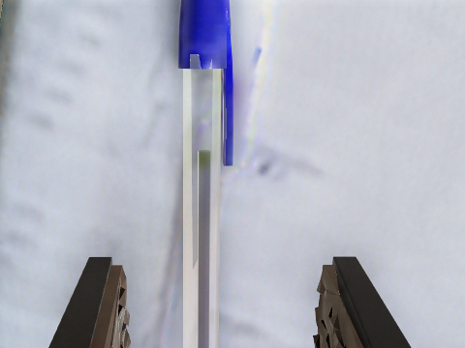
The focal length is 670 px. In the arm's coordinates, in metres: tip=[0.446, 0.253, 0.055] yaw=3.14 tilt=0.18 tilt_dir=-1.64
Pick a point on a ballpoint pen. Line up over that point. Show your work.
Ballpoint pen: pixel (202, 209)
Spot straight below the gripper: (215, 277)
Offset right in the image ≈ -0.003 m
Offset up in the image ≈ 0.016 m
Image right, in the arm's axes = (cos(yaw), sin(yaw)) = (cos(3.14), sin(3.14)) = (-1.000, 0.002)
Image up, in the arm's axes = (-sin(yaw), cos(yaw)) = (-0.002, -1.000)
Move = offset right · image right + offset up · image up = -0.003 · (-1.000, 0.002) + 0.016 · (-0.002, -1.000) = (0.003, -0.016) m
Target = tip + move = (0.446, 0.253) + (0.003, -0.016) = (0.449, 0.237) m
Distance to move = √(0.003² + (-0.016)²) = 0.016 m
Lined up to begin with (within 0.02 m)? 0.016 < 0.02, so yes
